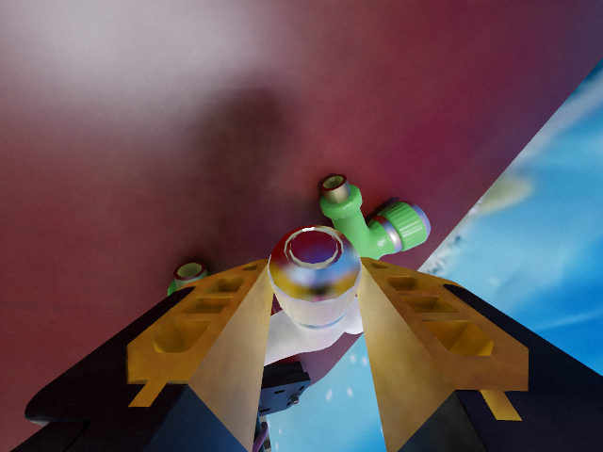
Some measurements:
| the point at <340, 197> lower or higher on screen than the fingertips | higher |
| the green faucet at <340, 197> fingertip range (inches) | 2.1 |
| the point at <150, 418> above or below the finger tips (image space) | below |
